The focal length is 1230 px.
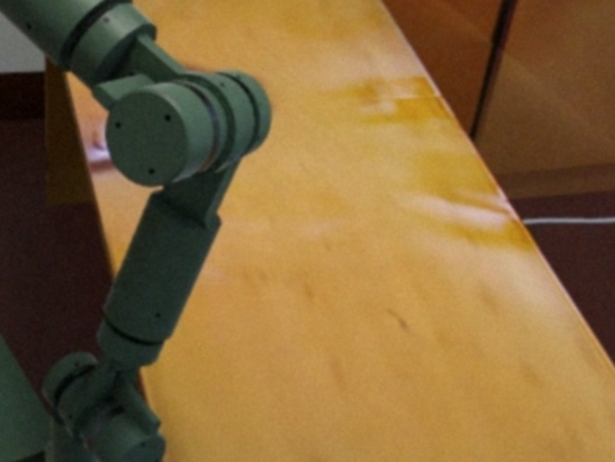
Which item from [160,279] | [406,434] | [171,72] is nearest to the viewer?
[171,72]

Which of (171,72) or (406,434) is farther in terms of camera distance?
(406,434)

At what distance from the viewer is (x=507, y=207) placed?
1.533 meters

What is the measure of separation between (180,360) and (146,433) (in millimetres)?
255

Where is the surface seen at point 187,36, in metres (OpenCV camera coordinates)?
(-0.172, -0.277, 1.755)

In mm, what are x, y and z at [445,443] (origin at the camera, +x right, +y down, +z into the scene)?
(135, 210, 1222)

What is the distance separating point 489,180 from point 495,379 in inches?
13.77

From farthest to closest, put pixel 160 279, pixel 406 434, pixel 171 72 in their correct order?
pixel 406 434
pixel 160 279
pixel 171 72

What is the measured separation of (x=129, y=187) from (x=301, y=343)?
319mm

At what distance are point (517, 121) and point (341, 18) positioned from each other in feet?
2.908

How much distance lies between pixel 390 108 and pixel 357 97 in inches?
1.88

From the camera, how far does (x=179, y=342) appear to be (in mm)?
1283

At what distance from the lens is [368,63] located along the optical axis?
69.11 inches

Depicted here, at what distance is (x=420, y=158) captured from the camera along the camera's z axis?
1.590 meters

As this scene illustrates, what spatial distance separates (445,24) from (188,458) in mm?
1458

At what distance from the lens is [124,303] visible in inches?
38.78

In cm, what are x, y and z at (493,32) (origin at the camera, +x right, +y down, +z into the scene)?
(36.7, -39.3, 247.6)

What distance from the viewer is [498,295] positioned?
55.28 inches

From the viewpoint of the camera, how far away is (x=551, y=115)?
2.656m

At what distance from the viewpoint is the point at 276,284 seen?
137.2 cm

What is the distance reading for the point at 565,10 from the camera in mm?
2484
